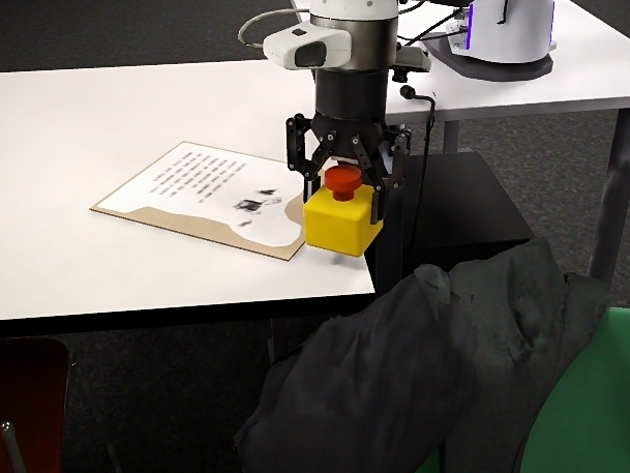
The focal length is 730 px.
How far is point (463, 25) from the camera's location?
1.268m

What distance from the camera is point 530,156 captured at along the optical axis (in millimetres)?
2633

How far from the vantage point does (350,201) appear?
790mm

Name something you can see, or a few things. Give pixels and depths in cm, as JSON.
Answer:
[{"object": "dark grey garment", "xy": [525, 325], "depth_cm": 71.9}, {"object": "cardboard sheet", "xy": [225, 197], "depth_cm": 95.9}, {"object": "dark grey jacket", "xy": [392, 363], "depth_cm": 67.3}, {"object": "stop button box", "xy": [332, 227], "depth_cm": 78.4}]

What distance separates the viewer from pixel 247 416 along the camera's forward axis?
161.0 cm

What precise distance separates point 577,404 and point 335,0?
1.579 feet

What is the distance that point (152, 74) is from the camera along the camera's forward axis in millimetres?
1350

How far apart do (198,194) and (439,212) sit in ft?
3.377

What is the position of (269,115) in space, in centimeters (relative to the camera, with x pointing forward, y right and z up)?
(118.6, -7.4, 19.8)

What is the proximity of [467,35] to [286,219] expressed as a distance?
0.574m

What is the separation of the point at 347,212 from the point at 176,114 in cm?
52.8

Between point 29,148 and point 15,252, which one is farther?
point 29,148

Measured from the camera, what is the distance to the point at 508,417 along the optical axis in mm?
704

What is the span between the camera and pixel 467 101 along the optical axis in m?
1.169

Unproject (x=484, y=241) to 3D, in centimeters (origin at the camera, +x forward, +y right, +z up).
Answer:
(176.5, 41.2, -1.3)

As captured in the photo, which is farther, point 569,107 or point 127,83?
point 127,83

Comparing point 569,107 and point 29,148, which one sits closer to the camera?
point 29,148

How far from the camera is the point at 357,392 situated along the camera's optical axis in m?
0.638
